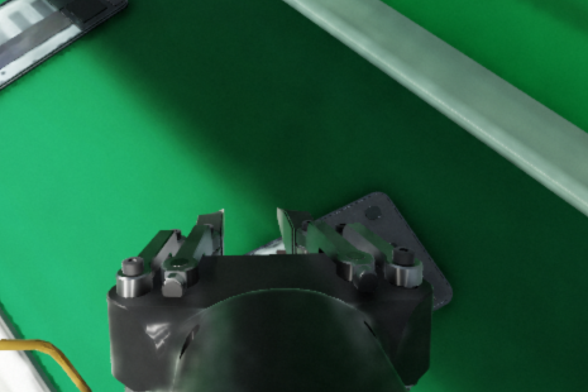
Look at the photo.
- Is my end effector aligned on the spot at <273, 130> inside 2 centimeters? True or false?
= false
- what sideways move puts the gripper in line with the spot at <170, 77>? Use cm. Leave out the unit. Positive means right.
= -5.7
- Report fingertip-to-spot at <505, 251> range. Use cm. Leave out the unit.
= 16.0
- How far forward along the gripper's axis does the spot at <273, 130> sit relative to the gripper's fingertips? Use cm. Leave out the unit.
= 6.5
